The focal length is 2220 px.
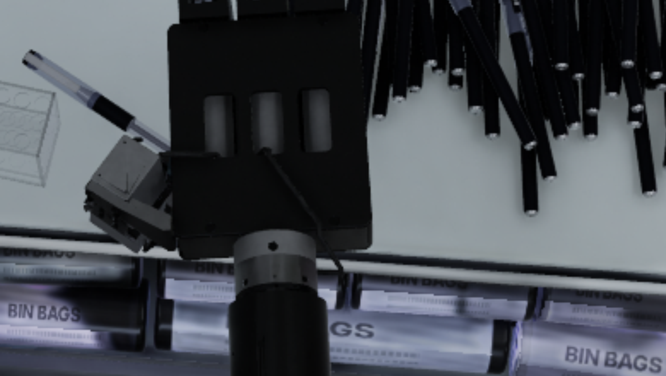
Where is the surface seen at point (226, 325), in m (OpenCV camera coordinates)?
(-0.075, 0.097, 1.569)

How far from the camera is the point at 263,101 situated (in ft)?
3.786

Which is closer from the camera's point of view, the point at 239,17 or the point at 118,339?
the point at 239,17

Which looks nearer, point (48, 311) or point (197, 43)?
point (197, 43)

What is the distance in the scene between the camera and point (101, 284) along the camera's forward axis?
1.548 metres

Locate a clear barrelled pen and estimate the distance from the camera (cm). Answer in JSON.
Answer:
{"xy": [36, 60], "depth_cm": 128.6}

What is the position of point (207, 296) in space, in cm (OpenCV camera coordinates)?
(-8.7, 7.5, 154.5)

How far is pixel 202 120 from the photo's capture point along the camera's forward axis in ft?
3.757

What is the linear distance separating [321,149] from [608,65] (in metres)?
0.323

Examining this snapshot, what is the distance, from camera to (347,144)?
1.138 m

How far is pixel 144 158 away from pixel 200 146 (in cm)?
3.2

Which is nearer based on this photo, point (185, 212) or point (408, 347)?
point (185, 212)

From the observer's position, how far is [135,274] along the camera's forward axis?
1.538 meters

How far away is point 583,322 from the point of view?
156.1 cm

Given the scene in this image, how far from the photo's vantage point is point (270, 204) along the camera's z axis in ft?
3.695

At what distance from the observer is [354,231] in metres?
1.127

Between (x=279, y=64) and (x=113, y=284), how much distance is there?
0.431 metres

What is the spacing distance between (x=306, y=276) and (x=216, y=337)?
1.533ft
